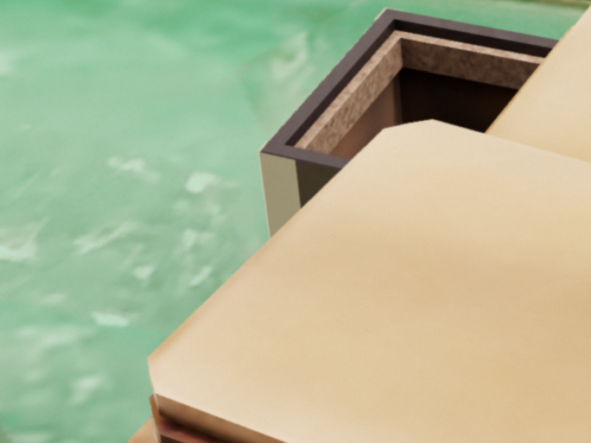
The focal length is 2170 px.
The range from the camera to the brown panel at (176, 439) is 36.4 cm.
Along the camera's viewing axis, the spot at pixel (448, 237) is 39.4 cm out.
The camera depth at the spot at pixel (448, 371) is 36.4 cm.
The spot at pixel (306, 112) has a depth from the camera of 81.8 cm.
The camera is separated from the spot at pixel (382, 271) by 38.8 cm.
